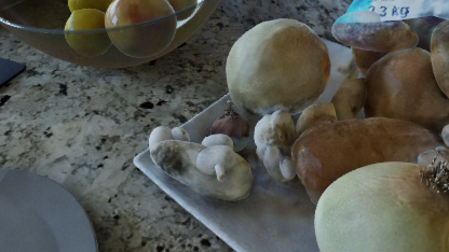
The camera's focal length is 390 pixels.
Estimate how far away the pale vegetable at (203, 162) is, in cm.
29.9
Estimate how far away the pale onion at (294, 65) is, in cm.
32.7
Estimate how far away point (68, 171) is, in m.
0.354
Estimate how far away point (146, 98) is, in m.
0.429
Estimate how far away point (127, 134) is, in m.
0.387
